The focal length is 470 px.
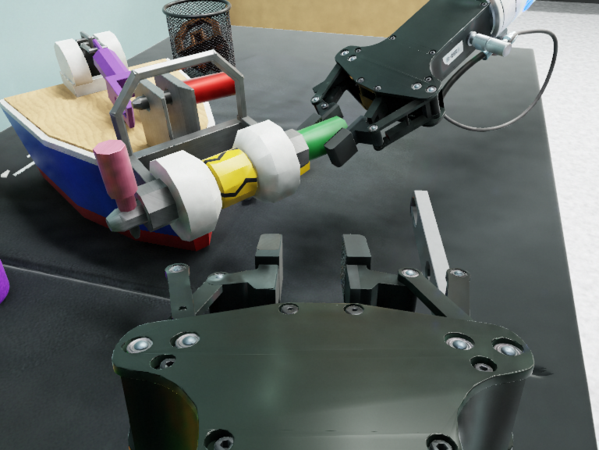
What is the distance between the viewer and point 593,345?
3.865 ft

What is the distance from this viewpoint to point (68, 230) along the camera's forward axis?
15.72 inches

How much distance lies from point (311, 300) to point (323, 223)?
89 millimetres

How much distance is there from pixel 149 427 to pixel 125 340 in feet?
0.063

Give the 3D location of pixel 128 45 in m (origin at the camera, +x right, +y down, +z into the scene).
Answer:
(-0.402, -0.421, 1.097)

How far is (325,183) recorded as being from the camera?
1.471 feet

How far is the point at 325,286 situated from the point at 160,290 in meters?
0.121

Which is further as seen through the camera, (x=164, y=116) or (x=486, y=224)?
(x=486, y=224)

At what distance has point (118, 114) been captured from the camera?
261 mm

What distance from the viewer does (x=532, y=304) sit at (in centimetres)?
32.6

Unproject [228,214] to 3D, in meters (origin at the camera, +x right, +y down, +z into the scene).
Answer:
(-0.063, -0.009, 0.413)

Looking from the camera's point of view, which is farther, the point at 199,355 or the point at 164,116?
the point at 164,116

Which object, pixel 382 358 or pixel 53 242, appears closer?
pixel 382 358

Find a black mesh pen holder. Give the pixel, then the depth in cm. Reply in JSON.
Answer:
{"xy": [190, 17], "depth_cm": 55.2}

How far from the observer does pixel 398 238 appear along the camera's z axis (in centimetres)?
38.3

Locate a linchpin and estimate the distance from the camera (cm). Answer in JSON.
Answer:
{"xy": [117, 187], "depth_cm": 22.8}

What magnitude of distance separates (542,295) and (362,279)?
0.246m

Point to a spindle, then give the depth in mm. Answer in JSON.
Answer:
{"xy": [318, 134], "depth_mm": 298}

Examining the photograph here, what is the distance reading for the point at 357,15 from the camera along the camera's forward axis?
1376 mm

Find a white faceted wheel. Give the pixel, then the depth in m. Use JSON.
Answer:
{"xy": [175, 171], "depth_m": 0.241}

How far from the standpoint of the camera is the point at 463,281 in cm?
13.7
